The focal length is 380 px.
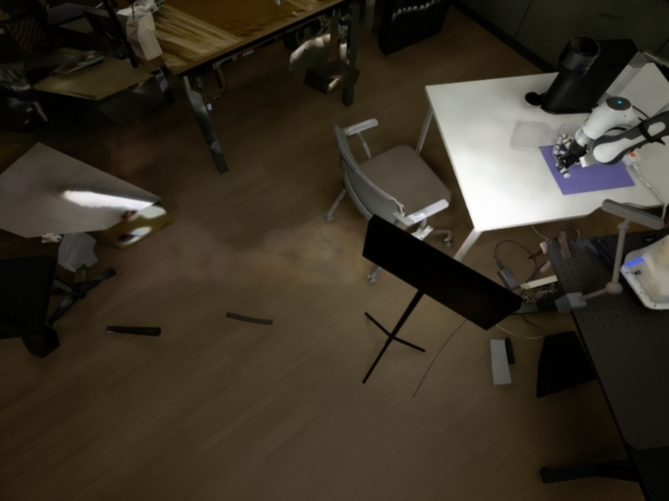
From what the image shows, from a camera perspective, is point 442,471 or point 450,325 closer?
point 442,471

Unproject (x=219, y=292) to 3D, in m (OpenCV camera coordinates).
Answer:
(-0.644, 0.237, 2.154)

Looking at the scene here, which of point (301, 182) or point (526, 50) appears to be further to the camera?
point (526, 50)

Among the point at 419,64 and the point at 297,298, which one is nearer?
the point at 297,298

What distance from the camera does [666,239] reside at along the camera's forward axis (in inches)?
48.03

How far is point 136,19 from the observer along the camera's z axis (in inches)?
64.52

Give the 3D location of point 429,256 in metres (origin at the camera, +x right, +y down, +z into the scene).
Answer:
(0.250, 0.015, 1.006)

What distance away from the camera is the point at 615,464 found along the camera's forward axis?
166.2 centimetres

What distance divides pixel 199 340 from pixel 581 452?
1.970 m

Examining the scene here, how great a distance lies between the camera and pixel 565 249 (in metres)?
1.416

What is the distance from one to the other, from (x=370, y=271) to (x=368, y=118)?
118.5 cm

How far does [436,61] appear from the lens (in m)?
3.013

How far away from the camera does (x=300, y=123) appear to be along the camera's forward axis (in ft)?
8.893

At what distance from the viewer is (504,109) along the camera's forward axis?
1.795 m

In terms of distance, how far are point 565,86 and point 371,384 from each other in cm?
164.8

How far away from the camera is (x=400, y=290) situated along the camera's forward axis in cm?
217.6

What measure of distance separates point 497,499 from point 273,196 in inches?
78.45

